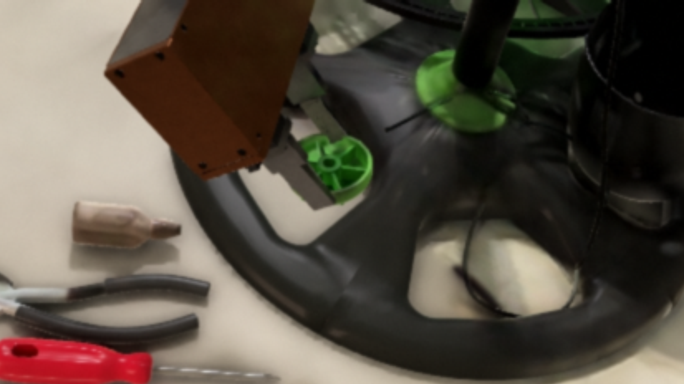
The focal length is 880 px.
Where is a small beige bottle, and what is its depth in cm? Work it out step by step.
Location: (136, 225)
Edges: (71, 221), (150, 228)
Size in the image = sqrt((150 - 71)^2 + (228 - 221)^2) = 79 px
Physical size ≈ 5.7 cm
Distance from the camera = focal length * physical size / size in the image = 880 * 5.7 / 79 = 63.5 cm
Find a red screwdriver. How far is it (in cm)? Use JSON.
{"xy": [40, 358], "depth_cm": 59.3}
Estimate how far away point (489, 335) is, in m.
0.685
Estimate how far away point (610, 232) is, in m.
0.756
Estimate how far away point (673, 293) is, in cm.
74.1
